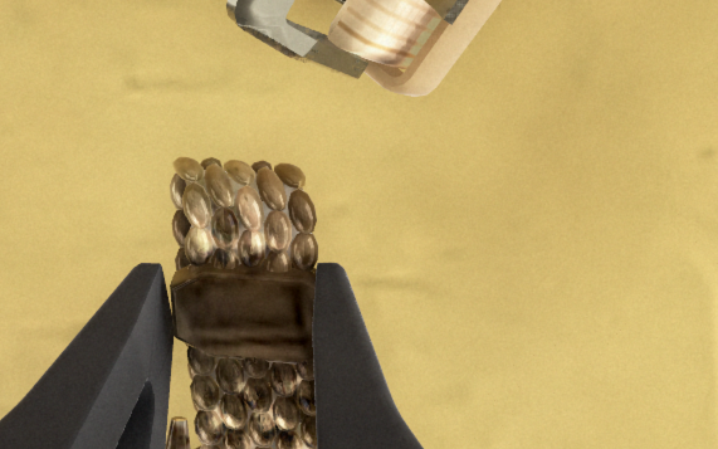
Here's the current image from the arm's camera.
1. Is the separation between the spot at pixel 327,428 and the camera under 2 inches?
No
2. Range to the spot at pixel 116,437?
4.0 inches from the camera.
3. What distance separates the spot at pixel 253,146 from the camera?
Estimated at 6.8 inches.
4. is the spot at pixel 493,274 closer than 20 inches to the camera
Yes
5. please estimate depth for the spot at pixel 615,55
Looks like 6.5 inches.
